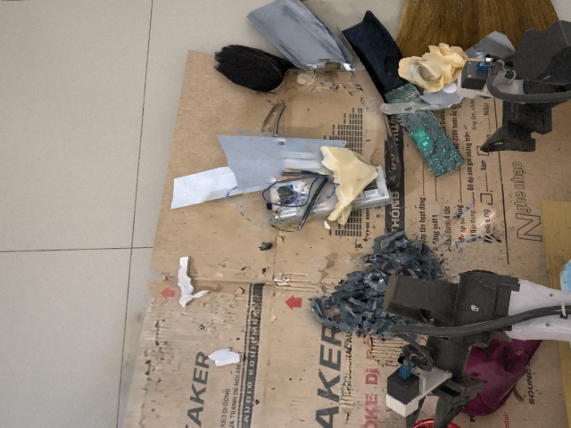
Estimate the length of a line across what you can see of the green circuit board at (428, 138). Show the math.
True size ≈ 14.0 cm
Edge pixels: (413, 114), (450, 171)
Apparent size = √((450 − 413)² + (171 − 114)²) = 68 px
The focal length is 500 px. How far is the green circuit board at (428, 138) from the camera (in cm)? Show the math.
Distance = focal length × true size ÷ apparent size = 500 × 14.0 ÷ 68 = 102.9 cm
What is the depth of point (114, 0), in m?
1.151
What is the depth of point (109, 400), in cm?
87.9
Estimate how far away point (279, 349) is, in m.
0.892
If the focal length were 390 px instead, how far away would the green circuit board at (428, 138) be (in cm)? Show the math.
Distance = focal length × true size ÷ apparent size = 390 × 14.0 ÷ 68 = 80.3 cm
